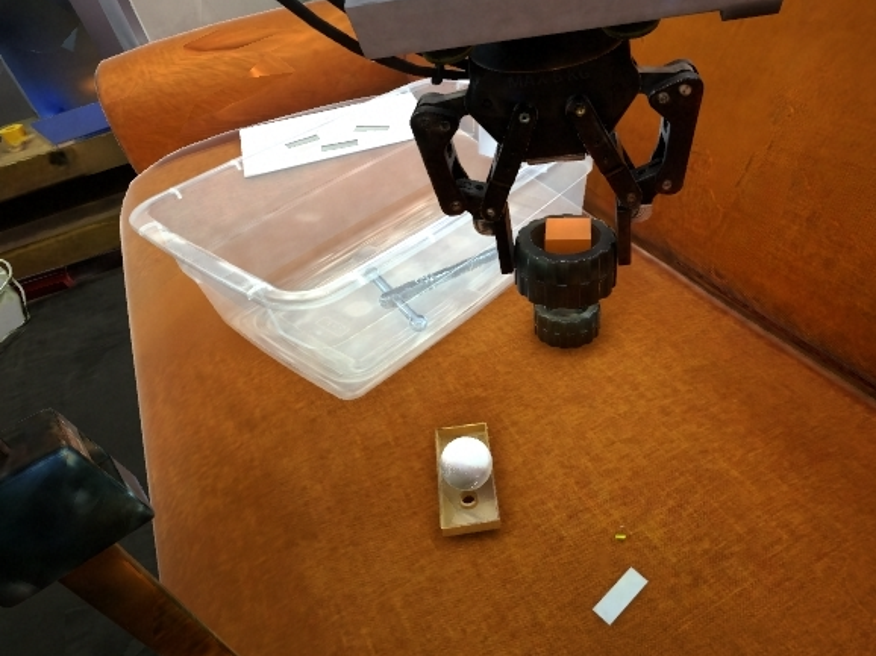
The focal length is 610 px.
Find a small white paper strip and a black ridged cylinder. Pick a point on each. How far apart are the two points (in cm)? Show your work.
Small white paper strip: at (616, 596), depth ≈ 36.3 cm
Black ridged cylinder: at (582, 276), depth ≈ 33.5 cm
Gap in the image plane ≈ 19.0 cm
Depth gap = 36.3 − 33.5 = 2.8 cm
Total distance = √(gap in the image plane² + depth gap²) = √(19.0² + 2.8²) = 19.2 cm
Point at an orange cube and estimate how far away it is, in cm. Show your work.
Pixel: (561, 238)
Opposite edges: (545, 236), (590, 236)
Size in the image = 590 − 545 = 45 px
Physical size ≈ 2.5 cm
Depth = focal length × physical size ÷ size in the image = 610 × 2.5 ÷ 45 = 33.9 cm
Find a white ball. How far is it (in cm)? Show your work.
Pixel: (459, 473)
Opposite edges: (439, 464), (492, 464)
Size in the image = 492 − 439 = 53 px
Physical size ≈ 3.6 cm
Depth = focal length × physical size ÷ size in the image = 610 × 3.6 ÷ 53 = 41.4 cm
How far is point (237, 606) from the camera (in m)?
0.407
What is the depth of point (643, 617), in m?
0.355
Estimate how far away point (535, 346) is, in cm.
54.2
